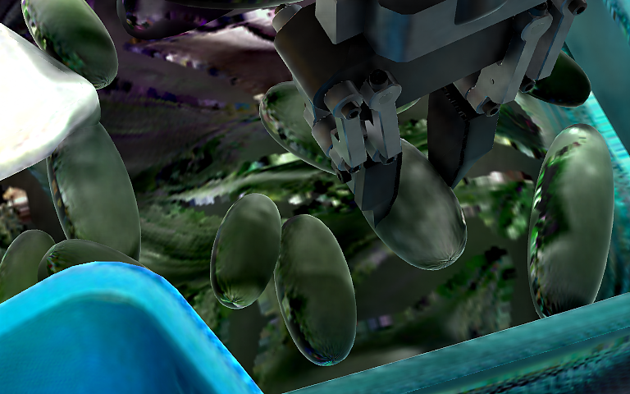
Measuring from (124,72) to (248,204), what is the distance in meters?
0.155

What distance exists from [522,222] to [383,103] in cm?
20.6

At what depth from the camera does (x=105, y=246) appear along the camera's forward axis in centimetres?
69.7

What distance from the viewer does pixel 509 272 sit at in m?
0.727

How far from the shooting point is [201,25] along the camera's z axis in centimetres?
81.7

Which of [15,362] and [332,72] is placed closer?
[332,72]

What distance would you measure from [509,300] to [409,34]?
23.8 cm

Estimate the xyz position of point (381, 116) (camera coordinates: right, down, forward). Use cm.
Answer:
(1.9, -2.3, 54.5)

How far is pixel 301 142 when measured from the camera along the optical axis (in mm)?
685

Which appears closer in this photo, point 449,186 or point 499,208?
point 449,186

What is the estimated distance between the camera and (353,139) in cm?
54.8

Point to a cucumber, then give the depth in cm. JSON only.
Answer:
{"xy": [427, 212], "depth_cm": 62.3}

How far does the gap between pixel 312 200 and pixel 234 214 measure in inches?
2.94

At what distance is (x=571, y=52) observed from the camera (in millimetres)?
820

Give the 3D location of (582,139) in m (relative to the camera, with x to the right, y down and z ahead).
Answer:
(0.104, -0.022, 0.728)

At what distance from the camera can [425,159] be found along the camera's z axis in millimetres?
639

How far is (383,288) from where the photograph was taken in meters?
0.720

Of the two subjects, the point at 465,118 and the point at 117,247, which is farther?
the point at 117,247
